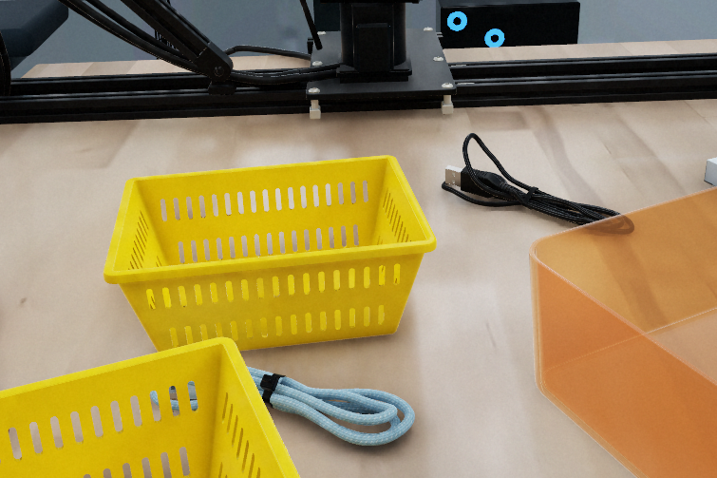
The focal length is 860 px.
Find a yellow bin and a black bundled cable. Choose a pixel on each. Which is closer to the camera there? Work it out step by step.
Yellow bin: pixel (255, 303), depth ~ 40.4 cm
Black bundled cable: pixel (468, 182), depth ~ 56.4 cm
Comparison: 40.4 < 56.4
Closer to the camera: yellow bin
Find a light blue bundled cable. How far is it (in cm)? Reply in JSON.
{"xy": [298, 400], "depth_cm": 37.1}
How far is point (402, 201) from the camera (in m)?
0.45
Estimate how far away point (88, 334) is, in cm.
44.2
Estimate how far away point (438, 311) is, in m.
0.45
